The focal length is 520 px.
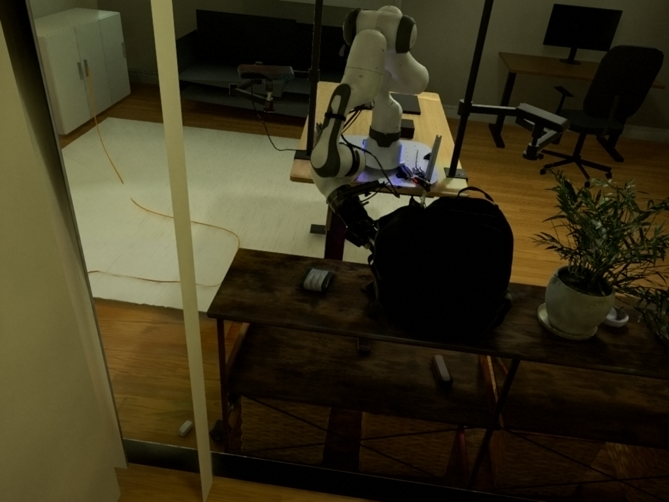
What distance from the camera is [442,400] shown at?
5.527 feet

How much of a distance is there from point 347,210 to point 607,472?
1.411 m

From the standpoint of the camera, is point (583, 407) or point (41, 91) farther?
point (583, 407)

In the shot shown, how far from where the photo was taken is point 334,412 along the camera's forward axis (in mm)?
2064

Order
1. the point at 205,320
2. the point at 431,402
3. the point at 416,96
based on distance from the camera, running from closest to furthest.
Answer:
1. the point at 431,402
2. the point at 205,320
3. the point at 416,96

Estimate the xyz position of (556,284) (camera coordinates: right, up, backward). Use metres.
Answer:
(0.630, -0.094, -1.476)

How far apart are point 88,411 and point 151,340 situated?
956mm

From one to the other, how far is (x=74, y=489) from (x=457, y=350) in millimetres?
1154

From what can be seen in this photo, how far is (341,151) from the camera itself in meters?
1.462

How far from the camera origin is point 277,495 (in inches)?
72.93

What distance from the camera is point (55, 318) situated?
126.9cm

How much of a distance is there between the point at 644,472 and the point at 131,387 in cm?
196.4

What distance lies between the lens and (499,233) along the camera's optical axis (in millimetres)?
1263

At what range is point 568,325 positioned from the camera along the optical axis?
4.887 ft

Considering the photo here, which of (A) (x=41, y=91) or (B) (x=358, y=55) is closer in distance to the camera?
(A) (x=41, y=91)

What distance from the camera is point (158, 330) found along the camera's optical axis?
250.2 centimetres

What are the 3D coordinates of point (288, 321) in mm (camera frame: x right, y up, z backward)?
(-132, -201, -1484)

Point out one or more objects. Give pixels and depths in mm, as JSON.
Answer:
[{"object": "black backpack", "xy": [453, 282], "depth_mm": 1331}, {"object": "green leafy plant", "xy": [566, 293], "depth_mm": 1445}]
